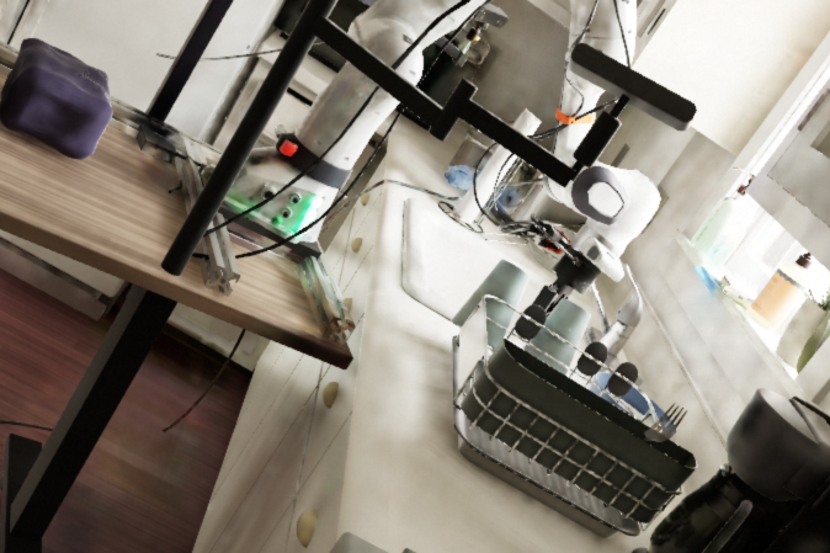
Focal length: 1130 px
width (the dark purple block): 0.16 meters
